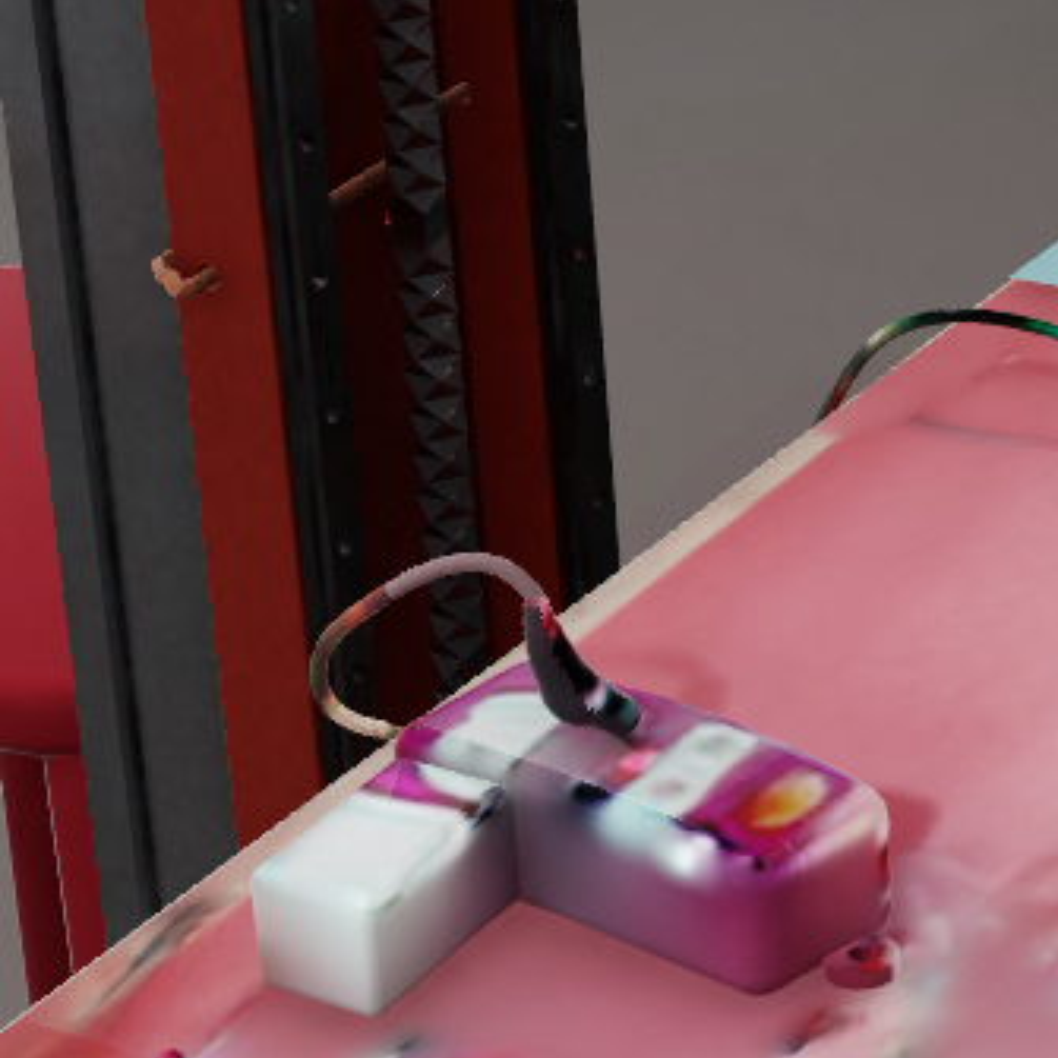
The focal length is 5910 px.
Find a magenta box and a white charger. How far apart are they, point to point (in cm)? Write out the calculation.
Magenta box: at (655, 860), depth ≈ 120.6 cm
White charger: at (456, 847), depth ≈ 121.2 cm
Gap in the image plane ≈ 4.1 cm
Depth gap = 121.2 - 120.6 = 0.6 cm
Straight-line distance = sqrt(gap in the image plane^2 + depth gap^2) = sqrt(4.1^2 + 0.6^2) = 4.1 cm
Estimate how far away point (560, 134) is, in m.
1.68
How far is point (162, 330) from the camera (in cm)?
165.4
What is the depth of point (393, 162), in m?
1.63
